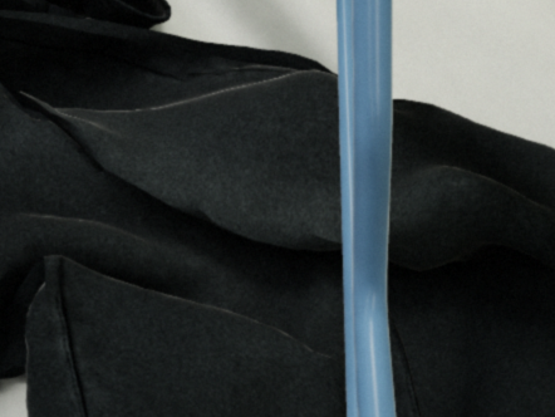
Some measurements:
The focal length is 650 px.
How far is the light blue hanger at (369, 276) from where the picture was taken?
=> ~71 millimetres
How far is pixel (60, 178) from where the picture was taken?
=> ~327 millimetres
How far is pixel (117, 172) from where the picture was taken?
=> ~322 millimetres
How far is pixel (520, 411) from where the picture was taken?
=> ~271 millimetres
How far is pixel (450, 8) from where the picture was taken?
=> ~497 millimetres
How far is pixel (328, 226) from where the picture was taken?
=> ~300 millimetres
